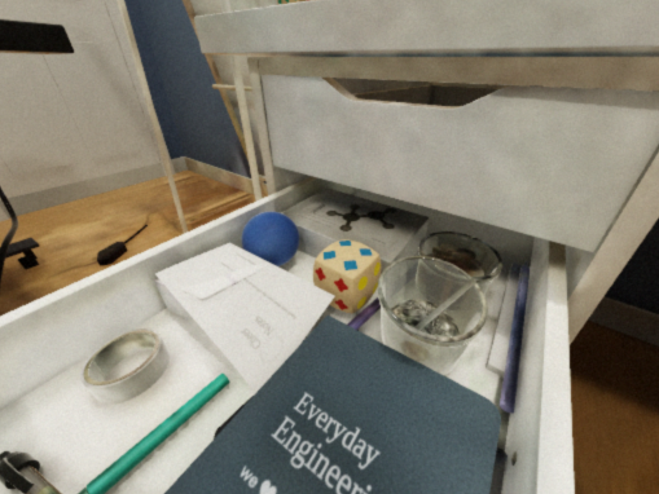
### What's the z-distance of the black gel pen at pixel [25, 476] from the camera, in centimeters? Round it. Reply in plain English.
The scene depth at the black gel pen at pixel [25, 476] is 17 centimeters.

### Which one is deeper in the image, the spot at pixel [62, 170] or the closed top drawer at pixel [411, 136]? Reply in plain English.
Of the two, the closed top drawer at pixel [411, 136] and the spot at pixel [62, 170], the farther is the spot at pixel [62, 170].

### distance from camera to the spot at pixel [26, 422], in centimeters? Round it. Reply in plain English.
From the look of it, the spot at pixel [26, 422] is 20 centimeters from the camera.

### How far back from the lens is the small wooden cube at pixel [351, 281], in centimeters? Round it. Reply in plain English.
From the look of it, the small wooden cube at pixel [351, 281] is 23 centimeters from the camera.

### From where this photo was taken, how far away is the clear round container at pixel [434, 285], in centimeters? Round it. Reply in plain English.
From the lens, the clear round container at pixel [434, 285] is about 24 centimeters away.

